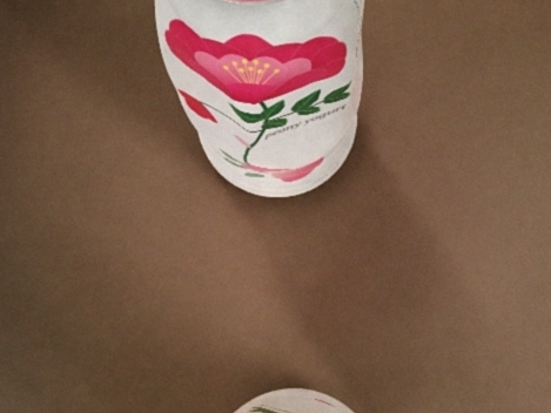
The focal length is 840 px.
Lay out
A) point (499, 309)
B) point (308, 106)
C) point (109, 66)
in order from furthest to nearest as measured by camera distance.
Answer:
point (109, 66) → point (499, 309) → point (308, 106)

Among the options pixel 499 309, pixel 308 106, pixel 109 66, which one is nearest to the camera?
pixel 308 106

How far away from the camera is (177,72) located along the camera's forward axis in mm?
247

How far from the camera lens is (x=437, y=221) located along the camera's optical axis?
0.359m

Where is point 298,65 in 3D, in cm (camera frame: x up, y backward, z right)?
(3.6, -21.4, 0.6)

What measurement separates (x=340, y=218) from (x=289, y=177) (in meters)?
0.044

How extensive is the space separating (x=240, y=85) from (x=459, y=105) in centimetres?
17.2

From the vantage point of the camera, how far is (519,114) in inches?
14.38

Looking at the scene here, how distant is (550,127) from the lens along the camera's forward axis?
1.193 feet

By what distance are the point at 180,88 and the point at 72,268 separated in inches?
5.01

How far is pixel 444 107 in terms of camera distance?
367mm

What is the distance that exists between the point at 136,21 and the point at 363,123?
0.111m

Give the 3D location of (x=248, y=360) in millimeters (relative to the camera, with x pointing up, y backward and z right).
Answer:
(-64, -352, -11)

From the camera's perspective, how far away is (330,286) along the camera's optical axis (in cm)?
35.6

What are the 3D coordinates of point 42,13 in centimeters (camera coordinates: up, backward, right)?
(8.6, -38.1, -10.4)

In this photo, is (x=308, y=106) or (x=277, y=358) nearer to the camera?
(x=308, y=106)

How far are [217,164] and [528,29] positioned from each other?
5.99 inches

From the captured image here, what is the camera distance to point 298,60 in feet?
0.697

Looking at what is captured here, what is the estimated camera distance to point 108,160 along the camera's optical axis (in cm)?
36.9

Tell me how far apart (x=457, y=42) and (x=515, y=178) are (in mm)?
66

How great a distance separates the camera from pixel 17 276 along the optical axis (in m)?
0.362
